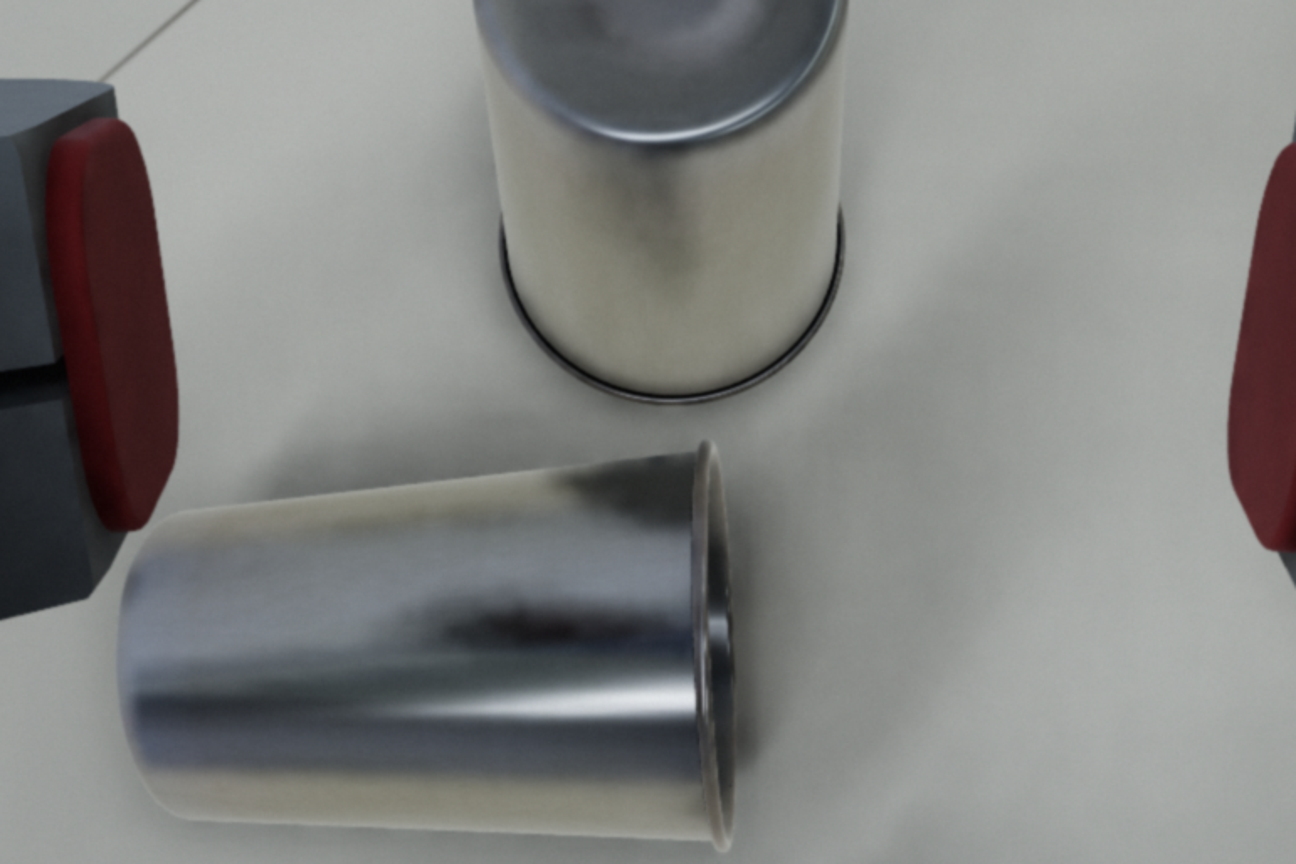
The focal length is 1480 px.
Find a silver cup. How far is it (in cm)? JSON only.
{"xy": [486, 666], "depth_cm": 19.6}
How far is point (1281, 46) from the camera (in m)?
0.272
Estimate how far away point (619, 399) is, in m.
0.258
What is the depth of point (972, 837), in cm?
24.8
